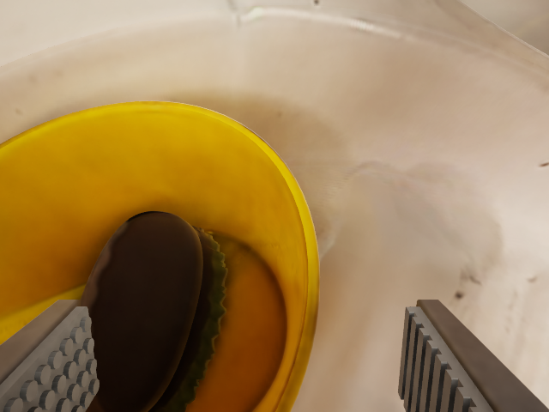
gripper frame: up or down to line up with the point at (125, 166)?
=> Up.
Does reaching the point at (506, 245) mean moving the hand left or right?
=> Right.
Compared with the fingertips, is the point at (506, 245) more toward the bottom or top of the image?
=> Top.
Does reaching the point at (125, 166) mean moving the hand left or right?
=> Left.
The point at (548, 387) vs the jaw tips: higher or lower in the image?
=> Lower.
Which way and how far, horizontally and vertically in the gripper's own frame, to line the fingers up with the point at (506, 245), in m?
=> Right 0.150 m, down 0.033 m.
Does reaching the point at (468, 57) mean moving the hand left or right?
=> Right.
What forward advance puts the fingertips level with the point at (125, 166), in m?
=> 0.120 m.
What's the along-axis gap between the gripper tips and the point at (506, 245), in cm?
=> 15.1 cm.
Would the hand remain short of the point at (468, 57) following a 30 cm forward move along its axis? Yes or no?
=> No.
